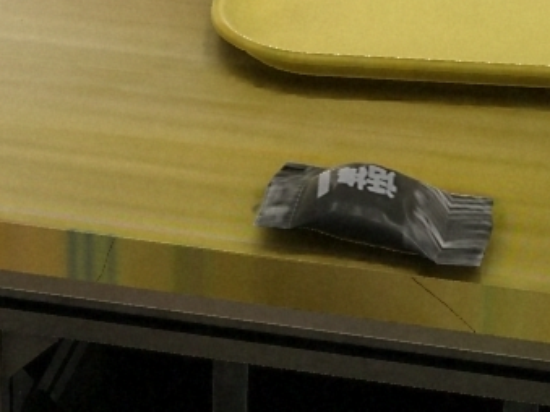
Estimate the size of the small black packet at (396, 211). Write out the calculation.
Real size: about 8.9 cm
Edge pixels: (267, 184), (491, 231)
Size in the image = sqrt((491 - 267)^2 + (231 - 184)^2) = 229 px
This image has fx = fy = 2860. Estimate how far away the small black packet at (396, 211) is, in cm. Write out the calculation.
Distance = focal length * real size / size in the image = 2860 * 8.9 / 229 = 111.2 cm
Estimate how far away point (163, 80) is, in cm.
121.6
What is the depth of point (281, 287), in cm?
108.2
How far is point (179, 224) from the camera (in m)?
1.100
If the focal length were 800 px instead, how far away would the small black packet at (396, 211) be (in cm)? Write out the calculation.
Distance = focal length * real size / size in the image = 800 * 8.9 / 229 = 31.1 cm
